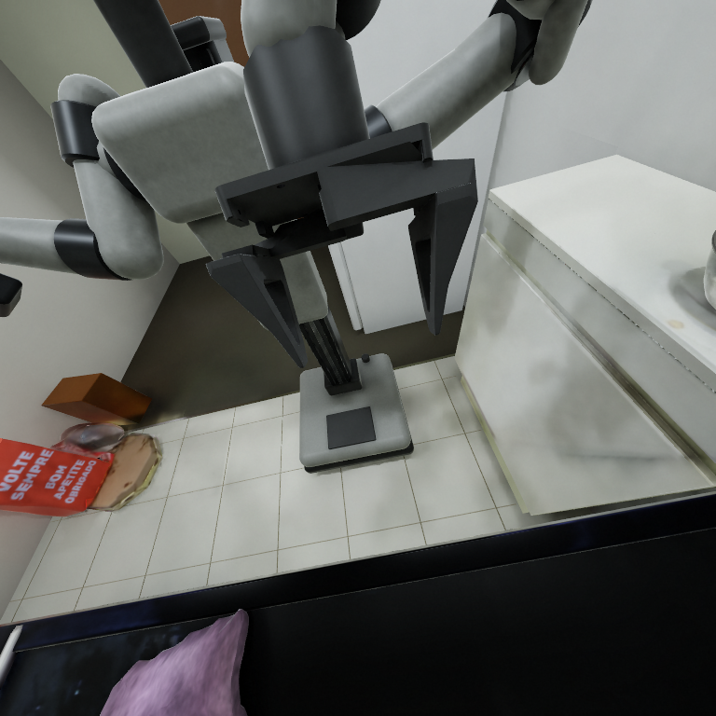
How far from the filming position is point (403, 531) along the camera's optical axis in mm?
963

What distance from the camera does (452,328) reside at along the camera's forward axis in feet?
4.857

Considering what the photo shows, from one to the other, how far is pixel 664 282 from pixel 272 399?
1472 mm

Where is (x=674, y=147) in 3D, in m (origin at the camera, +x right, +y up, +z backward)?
(0.587, 0.390, -0.457)

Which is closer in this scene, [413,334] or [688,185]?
[688,185]

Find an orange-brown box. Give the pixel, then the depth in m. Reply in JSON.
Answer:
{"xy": [125, 404], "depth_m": 1.455}

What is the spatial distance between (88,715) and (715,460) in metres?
0.661

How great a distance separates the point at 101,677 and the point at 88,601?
1.423 meters

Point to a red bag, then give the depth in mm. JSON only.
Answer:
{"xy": [37, 474], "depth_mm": 1116}

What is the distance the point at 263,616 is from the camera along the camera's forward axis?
22.0 cm

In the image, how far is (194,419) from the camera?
1459mm

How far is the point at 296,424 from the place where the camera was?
1314mm

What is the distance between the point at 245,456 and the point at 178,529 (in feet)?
1.294

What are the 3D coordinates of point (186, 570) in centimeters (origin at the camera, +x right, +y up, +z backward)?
(-71.4, -88.6, -102.9)

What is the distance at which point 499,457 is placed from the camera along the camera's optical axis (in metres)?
1.018

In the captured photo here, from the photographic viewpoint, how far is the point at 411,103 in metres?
0.285

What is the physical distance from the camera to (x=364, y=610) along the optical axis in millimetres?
210

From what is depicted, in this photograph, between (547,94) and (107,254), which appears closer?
(107,254)

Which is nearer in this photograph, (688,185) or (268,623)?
(268,623)
